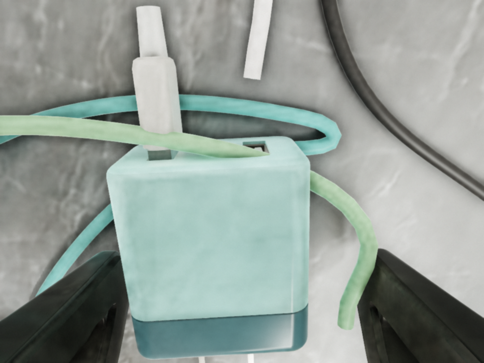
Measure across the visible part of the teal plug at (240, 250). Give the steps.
Real size ≈ 3.8 cm
Opposite edges: (120, 257), (309, 247)
Size in pixels = √((309 − 120)² + (257 − 247)²) = 189 px
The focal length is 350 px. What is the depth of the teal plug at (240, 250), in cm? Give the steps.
Distance from the camera = focal length × real size ÷ size in pixels = 350 × 3.8 ÷ 189 = 7.0 cm
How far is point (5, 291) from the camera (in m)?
0.10
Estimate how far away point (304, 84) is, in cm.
8.5
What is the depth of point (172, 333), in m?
0.07
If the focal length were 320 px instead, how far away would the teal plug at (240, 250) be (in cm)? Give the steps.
Distance from the camera = focal length × real size ÷ size in pixels = 320 × 3.8 ÷ 189 = 6.4 cm
